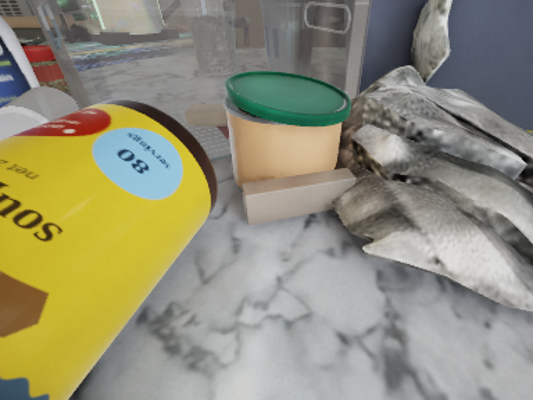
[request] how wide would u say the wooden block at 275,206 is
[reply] 28 millimeters.
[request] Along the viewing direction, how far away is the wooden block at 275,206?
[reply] 181 millimeters.
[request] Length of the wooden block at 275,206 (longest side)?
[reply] 72 millimeters.
